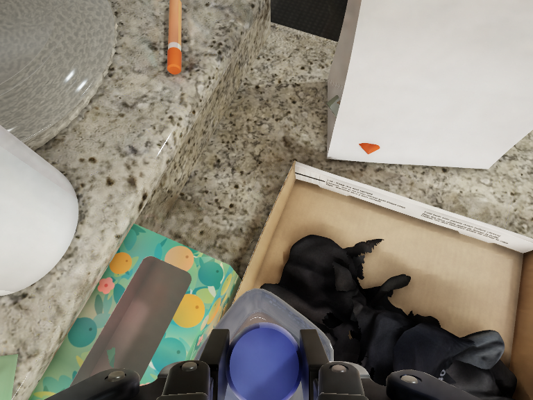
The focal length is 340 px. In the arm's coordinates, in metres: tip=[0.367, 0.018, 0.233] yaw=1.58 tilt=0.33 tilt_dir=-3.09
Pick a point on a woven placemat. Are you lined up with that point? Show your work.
Woven placemat: at (62, 123)
Going straight down, the gripper lands at: (267, 345)
Error right in the picture: about -0.232 m
Error up in the picture: about 0.230 m
Picture right, in the arm's axes = (cos(yaw), sin(yaw)) = (cos(1.58), sin(1.58)) = (-0.009, 1.000)
Picture up, in the arm's axes = (-sin(yaw), cos(yaw)) = (-1.000, -0.009)
Move = error right * picture right + error up * picture up = -0.232 * (-0.009, 1.000) + 0.230 * (-1.000, -0.009) = (-0.228, -0.234) m
New position = tip + move = (0.367, 0.018) + (-0.228, -0.234) = (0.139, -0.216) m
Length of the move = sqrt((-0.228)^2 + (-0.234)^2) = 0.327 m
Lined up (within 0.02 m)? 0.327 >= 0.02, so no
